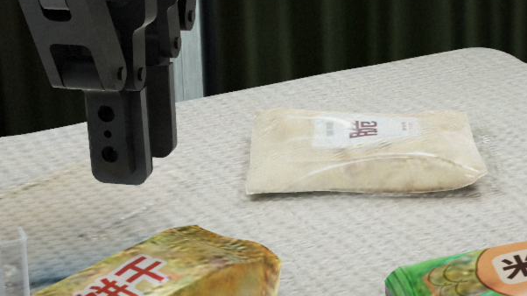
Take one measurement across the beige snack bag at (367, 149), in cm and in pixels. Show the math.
Actual size ≈ 14.1 cm
Edge pixels: (250, 150), (477, 149)
Size in pixels = sqrt((477 - 250)^2 + (150 - 149)^2) = 227 px
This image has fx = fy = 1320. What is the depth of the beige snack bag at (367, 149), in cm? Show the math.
Distance = focal length * actual size / size in pixels = 1320 * 14.1 / 227 = 82.0 cm
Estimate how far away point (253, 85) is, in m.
1.277
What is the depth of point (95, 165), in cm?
48.8
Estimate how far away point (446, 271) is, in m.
0.633
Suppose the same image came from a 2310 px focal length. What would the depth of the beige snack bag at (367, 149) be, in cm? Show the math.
Distance = focal length * actual size / size in pixels = 2310 * 14.1 / 227 = 143.5 cm
